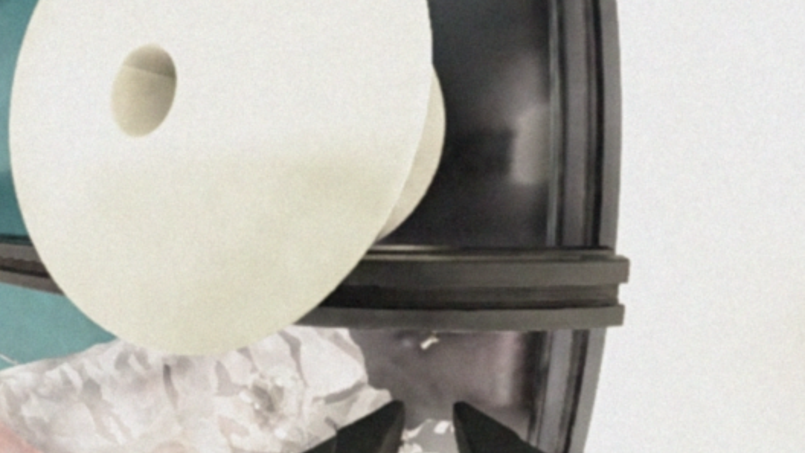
The surface at [29, 337]: still ahead of the fingertips after they advance 0.03 meters in the direction they face? Yes or no?
Yes.

Would you say the surface at [20, 318] is left or right of the gripper?
From what I can see, left.

What depth would a depth sensor at the camera report for the surface at [20, 318]?
0.164 meters from the camera.

Please report the left/right offset of the surface at [29, 337] from the gripper.
Approximately 0.244 meters to the left.

